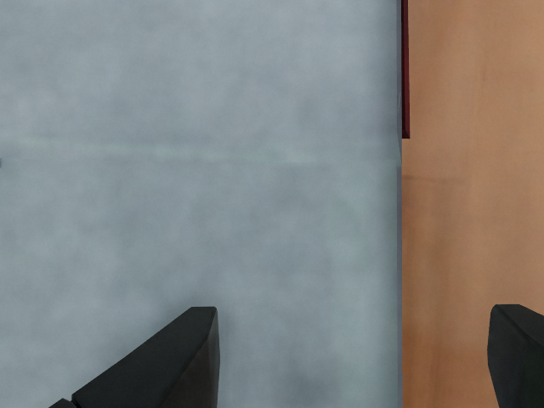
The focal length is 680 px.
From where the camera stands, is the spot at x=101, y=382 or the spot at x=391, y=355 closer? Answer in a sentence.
Between the spot at x=391, y=355 and the spot at x=101, y=382, the nearer to the camera turns out to be the spot at x=101, y=382.

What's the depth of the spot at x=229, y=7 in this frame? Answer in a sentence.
The spot at x=229, y=7 sits 0.128 m from the camera.

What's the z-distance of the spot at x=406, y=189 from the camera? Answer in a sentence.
The camera depth at the spot at x=406, y=189 is 0.225 m.

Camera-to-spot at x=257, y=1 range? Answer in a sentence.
From the lens, the spot at x=257, y=1 is about 0.128 m away.

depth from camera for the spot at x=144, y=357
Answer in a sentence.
In camera coordinates, the spot at x=144, y=357 has a depth of 0.085 m.

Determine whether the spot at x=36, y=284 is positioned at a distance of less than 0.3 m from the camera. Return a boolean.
True

